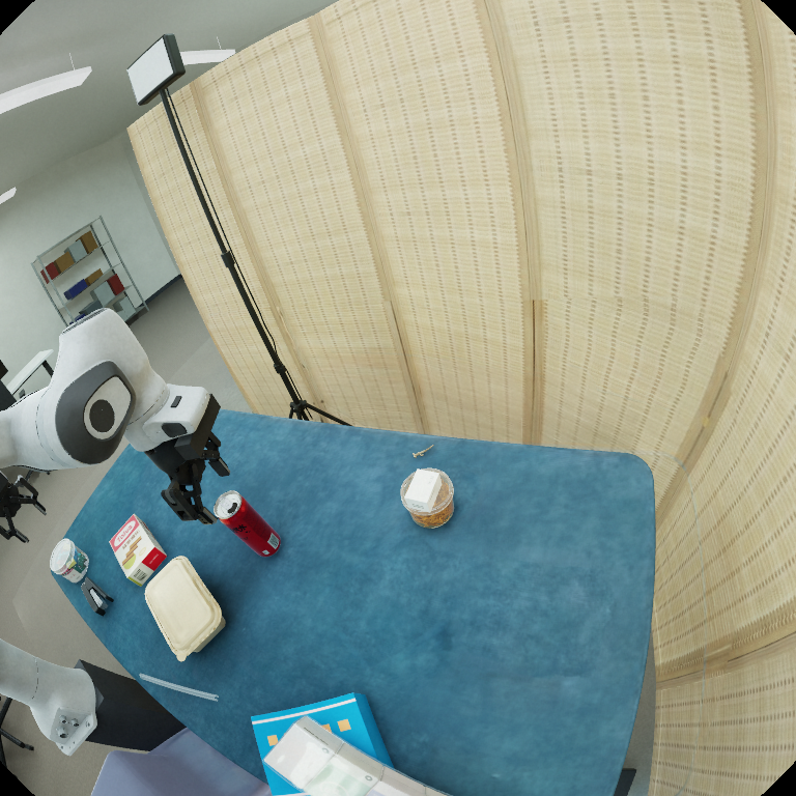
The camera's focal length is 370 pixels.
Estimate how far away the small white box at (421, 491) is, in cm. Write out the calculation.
Actual span ≈ 6.2 cm
Endpoints: (415, 508), (430, 471)
Span in the image = √((430 - 415)² + (508 - 471)²) = 40 px
Distance = focal length × actual span / span in the image = 370 × 6.2 / 40 = 57.4 cm
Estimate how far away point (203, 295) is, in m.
1.496
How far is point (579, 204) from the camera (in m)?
0.637
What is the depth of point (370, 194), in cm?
98.6
